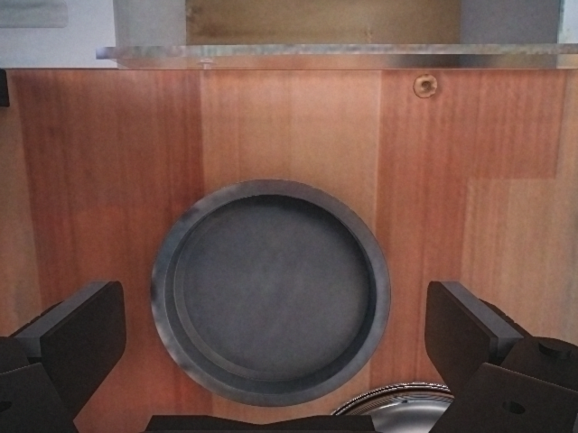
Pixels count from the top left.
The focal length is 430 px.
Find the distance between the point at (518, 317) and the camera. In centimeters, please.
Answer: Close to 15.3 cm.
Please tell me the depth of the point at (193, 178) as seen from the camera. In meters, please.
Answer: About 0.144 m from the camera.
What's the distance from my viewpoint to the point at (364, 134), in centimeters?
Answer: Looks like 14.1 cm.
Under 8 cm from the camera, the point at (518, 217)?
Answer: No
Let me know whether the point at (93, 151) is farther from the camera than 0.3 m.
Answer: No
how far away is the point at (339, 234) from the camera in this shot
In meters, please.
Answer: It's about 0.122 m away.
